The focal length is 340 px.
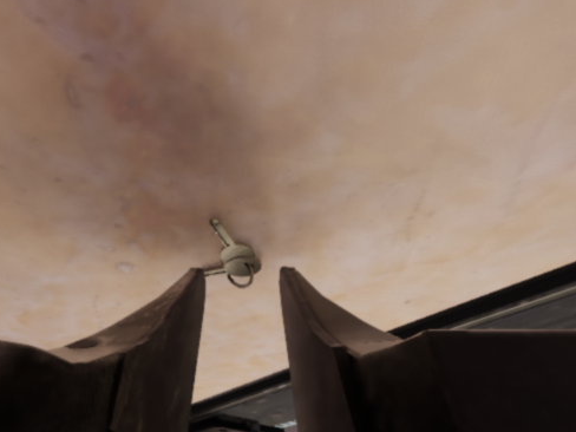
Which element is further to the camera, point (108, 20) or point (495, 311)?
point (495, 311)

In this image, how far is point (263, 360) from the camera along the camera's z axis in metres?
0.25

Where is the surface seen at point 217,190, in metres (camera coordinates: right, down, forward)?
(-0.027, -0.010, 0.126)

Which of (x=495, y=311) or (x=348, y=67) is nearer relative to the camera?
(x=348, y=67)

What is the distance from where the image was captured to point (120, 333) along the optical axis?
0.253 ft

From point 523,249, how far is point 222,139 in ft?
0.51

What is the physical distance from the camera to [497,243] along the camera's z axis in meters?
0.17

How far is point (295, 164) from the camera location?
121mm

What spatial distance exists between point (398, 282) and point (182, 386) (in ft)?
0.41

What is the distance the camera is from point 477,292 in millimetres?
205

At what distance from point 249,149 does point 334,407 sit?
0.08m

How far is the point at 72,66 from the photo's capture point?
0.09 metres

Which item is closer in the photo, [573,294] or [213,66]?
[213,66]

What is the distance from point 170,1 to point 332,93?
1.96 inches

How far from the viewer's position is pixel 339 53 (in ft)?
0.31

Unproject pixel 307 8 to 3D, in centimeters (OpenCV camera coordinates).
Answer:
(0.4, -5.1, 8.5)

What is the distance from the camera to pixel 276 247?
15.5 cm
